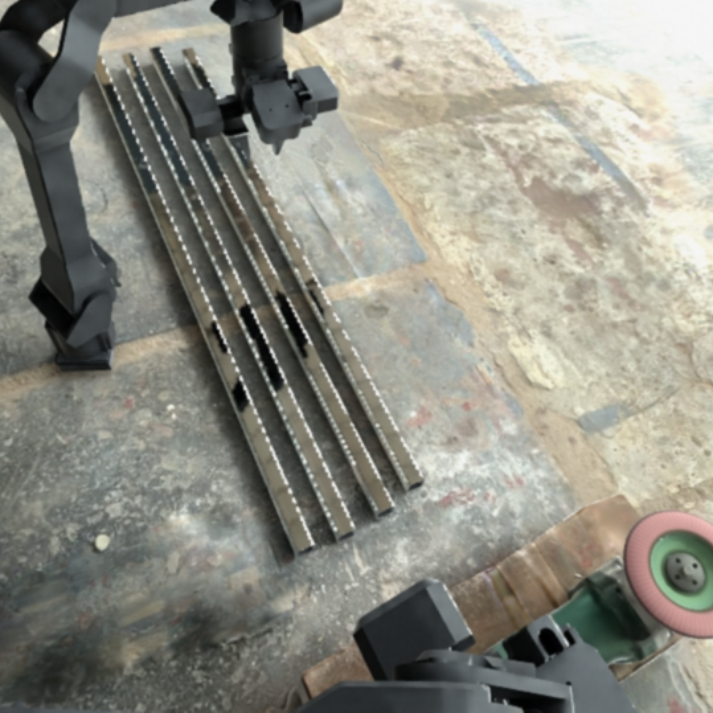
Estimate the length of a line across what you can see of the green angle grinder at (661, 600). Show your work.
True size ≈ 9.6 cm
Edge pixels: (616, 555), (699, 638)
Size in pixels = √((699 − 616)² + (638 − 555)²) = 117 px
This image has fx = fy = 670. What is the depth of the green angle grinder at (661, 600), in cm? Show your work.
Depth = focal length × true size ÷ size in pixels = 670 × 9.6 ÷ 117 = 55.0 cm
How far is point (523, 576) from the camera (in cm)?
65.4
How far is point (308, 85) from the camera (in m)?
0.794
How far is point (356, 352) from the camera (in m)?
0.877
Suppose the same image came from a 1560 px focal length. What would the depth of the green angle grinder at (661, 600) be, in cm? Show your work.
Depth = focal length × true size ÷ size in pixels = 1560 × 9.6 ÷ 117 = 128.0 cm
